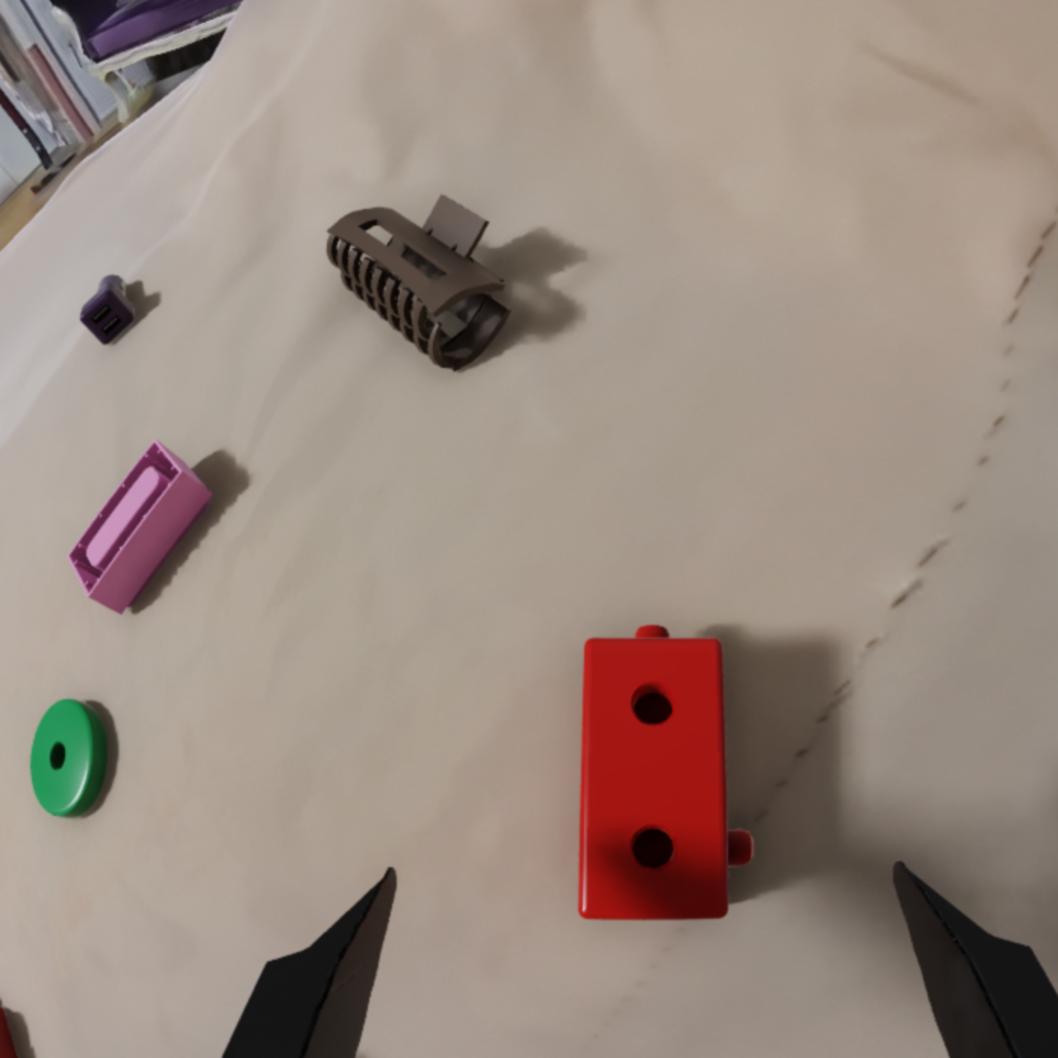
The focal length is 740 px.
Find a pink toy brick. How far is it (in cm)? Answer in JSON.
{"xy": [143, 524], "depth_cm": 24.2}
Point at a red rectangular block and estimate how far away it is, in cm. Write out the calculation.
Position in the image: (668, 730)
Opposite edges: (581, 771), (726, 771)
Size in the image = 726 - 581 = 145 px
True size: about 3.4 cm
Distance from the camera = focal length * true size / size in the image = 740 * 3.4 / 145 = 17.4 cm
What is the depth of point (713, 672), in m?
0.178
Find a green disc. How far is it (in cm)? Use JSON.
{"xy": [73, 760], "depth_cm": 22.0}
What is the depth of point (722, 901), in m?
0.153
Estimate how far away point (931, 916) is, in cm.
10.8
